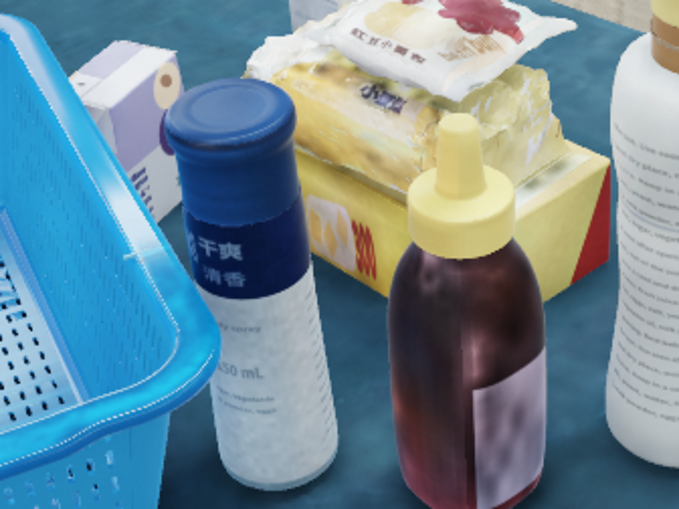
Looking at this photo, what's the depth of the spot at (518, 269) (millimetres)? Approximately 539 millimetres.
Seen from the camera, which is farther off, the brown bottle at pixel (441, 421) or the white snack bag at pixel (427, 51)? The white snack bag is further away.
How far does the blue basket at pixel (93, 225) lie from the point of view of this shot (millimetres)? Estimated at 644 millimetres.
